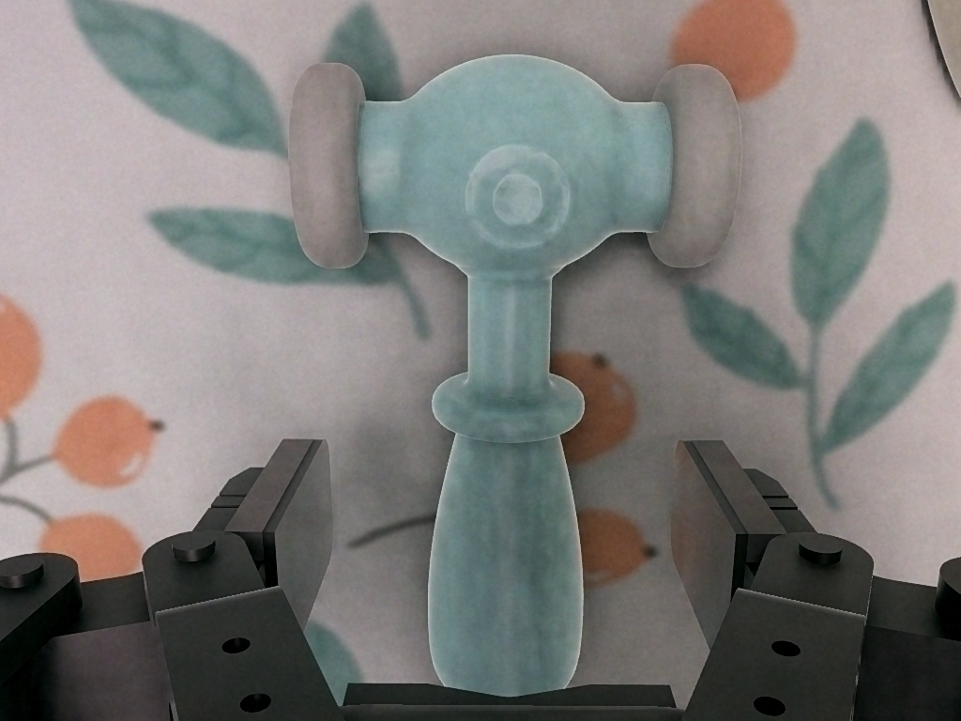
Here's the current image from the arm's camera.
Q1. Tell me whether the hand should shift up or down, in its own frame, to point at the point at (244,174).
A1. up

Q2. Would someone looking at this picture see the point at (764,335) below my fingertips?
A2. no

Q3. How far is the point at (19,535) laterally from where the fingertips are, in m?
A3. left: 0.104 m

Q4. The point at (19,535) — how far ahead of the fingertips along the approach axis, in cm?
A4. ~3.9 cm

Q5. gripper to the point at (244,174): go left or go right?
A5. left

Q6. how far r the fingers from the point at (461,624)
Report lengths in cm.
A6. ~3.2 cm

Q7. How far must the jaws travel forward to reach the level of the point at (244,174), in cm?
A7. ~4.0 cm

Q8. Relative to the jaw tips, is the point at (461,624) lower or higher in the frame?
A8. lower

